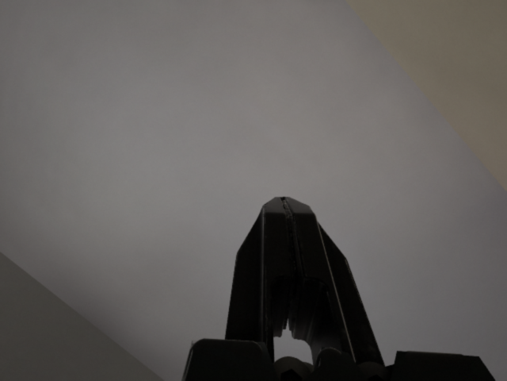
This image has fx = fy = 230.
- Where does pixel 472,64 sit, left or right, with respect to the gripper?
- right
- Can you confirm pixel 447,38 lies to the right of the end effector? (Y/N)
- Y
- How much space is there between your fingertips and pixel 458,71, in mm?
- roughly 428 millimetres
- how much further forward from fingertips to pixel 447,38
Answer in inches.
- roughly 11.7 inches
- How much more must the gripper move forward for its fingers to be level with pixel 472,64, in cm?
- roughly 27.8 centimetres
